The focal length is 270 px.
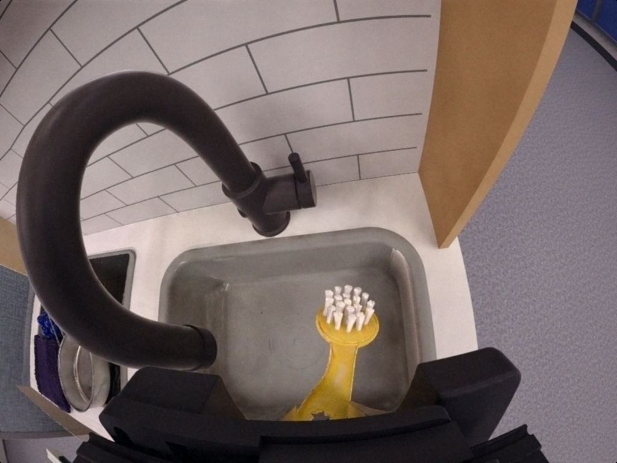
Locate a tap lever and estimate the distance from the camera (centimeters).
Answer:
(306,199), 18.8 centimeters

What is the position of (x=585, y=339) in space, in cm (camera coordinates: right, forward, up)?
(101.4, 52.6, -39.4)

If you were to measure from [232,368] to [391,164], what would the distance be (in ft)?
0.857

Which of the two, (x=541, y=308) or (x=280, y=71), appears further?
(x=541, y=308)

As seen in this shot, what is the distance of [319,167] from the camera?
0.714ft

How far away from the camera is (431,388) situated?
0.037 meters

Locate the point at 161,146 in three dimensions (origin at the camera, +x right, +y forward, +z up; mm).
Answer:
(-114, 176, 66)

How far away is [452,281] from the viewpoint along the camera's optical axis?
183 millimetres

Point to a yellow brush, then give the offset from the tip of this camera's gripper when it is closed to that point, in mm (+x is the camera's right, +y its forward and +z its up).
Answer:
[343, 329], offset (15, 25, 42)

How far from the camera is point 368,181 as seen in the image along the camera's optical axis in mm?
234

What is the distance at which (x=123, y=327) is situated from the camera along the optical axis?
7.3 centimetres

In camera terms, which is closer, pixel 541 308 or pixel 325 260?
pixel 325 260

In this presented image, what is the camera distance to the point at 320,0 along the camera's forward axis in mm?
93

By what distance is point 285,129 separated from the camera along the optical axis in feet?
0.576

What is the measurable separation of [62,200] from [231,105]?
0.124 metres

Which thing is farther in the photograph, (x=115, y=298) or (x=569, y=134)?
(x=569, y=134)

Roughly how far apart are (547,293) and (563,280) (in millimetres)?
102

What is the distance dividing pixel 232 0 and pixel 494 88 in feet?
0.401

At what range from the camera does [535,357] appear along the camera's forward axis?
0.579m
